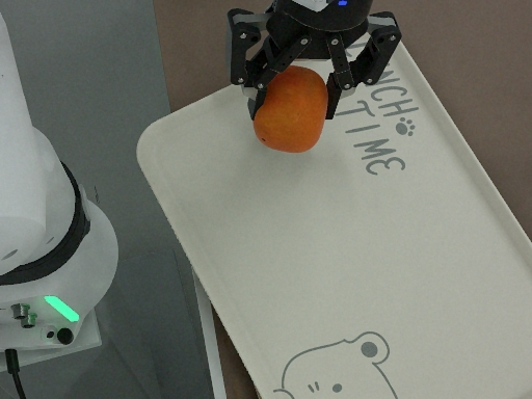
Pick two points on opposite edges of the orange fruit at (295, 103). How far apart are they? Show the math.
Physical size ≈ 7.4 cm
Edge pixels: (277, 150), (310, 68)
Size in the image = √((310 - 277)² + (150 - 68)²) = 88 px
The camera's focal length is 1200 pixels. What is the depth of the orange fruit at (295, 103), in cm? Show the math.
Depth = focal length · physical size / size in the image = 1200 · 7.4 / 88 = 100.9 cm
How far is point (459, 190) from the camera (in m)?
1.05
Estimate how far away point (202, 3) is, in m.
1.16
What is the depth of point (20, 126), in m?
0.85
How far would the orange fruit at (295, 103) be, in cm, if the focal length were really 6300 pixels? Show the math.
Depth = focal length · physical size / size in the image = 6300 · 7.4 / 88 = 529.8 cm
